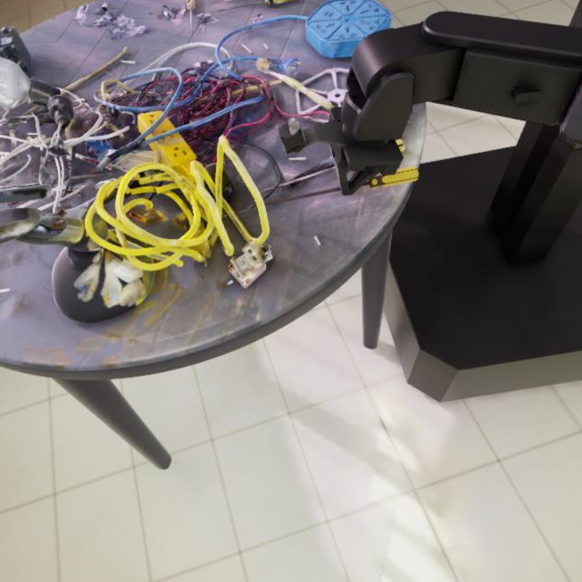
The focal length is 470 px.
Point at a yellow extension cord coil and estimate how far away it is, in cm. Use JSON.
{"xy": [136, 177], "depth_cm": 65.1}
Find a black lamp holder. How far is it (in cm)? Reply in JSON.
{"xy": [62, 112], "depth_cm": 78.9}
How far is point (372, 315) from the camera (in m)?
1.137
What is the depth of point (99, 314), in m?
0.600
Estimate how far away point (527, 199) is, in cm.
98.7
